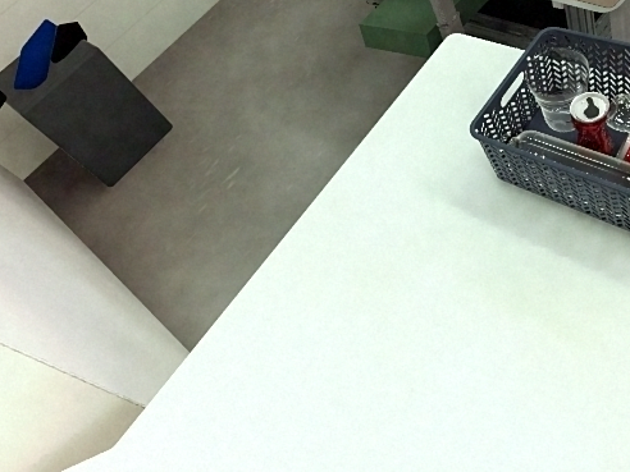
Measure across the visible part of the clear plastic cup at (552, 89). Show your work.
Real size ≈ 10.6 cm
Opposite edges: (544, 116), (567, 47)
Size in pixels = √((567 - 544)² + (116 - 47)²) = 73 px
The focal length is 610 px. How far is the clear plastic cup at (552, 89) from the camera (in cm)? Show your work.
Depth = focal length · real size / size in pixels = 610 · 10.6 / 73 = 88.6 cm
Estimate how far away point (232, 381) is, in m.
0.872
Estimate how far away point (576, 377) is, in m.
0.726
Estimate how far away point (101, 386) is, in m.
0.998
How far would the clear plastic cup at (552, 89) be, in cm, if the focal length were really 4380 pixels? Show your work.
Depth = focal length · real size / size in pixels = 4380 · 10.6 / 73 = 636.0 cm
